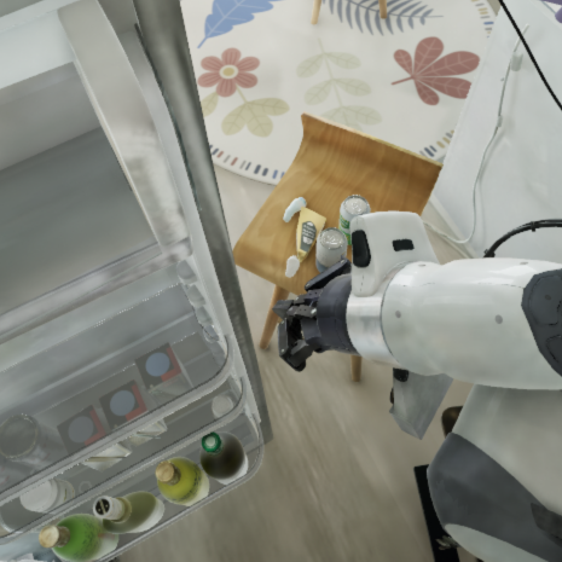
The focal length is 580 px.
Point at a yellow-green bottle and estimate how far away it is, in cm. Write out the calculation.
Pixel: (192, 487)
Endpoints: (160, 492), (200, 469)
Span in pixels = sqrt((200 - 160)^2 + (492 - 469)^2) = 46 px
True span: about 7.6 cm
Depth = focal length * true span / span in pixels = 580 * 7.6 / 46 = 95.8 cm
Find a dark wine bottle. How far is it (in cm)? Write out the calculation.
Pixel: (222, 457)
Endpoints: (202, 467), (242, 446)
Span in pixels = sqrt((242 - 202)^2 + (467 - 446)^2) = 45 px
True span: about 7.3 cm
Depth = focal length * true span / span in pixels = 580 * 7.3 / 45 = 94.1 cm
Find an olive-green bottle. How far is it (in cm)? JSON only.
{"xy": [143, 511], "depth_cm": 92.8}
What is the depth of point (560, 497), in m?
0.36
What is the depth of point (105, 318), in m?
0.69
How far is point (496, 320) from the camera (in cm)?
35.5
